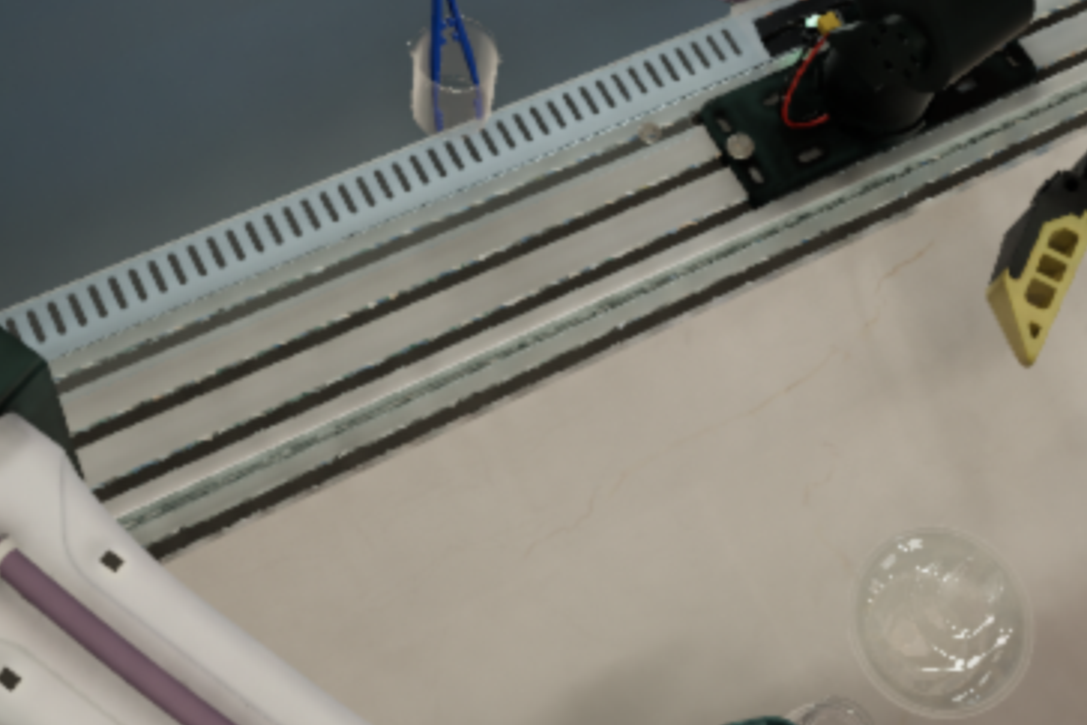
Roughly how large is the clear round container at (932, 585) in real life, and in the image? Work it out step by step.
Physical size ~ 8.9 cm
Edge pixels: (940, 524), (940, 719)
Size in the image = 719 - 524 = 195 px
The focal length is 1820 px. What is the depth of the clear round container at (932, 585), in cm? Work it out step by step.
Depth = focal length * physical size / size in the image = 1820 * 8.9 / 195 = 83.1 cm
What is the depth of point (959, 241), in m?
1.009
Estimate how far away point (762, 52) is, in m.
1.056
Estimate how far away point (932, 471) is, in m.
0.935
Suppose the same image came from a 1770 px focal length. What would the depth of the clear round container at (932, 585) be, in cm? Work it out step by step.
Depth = focal length * physical size / size in the image = 1770 * 8.9 / 195 = 80.8 cm
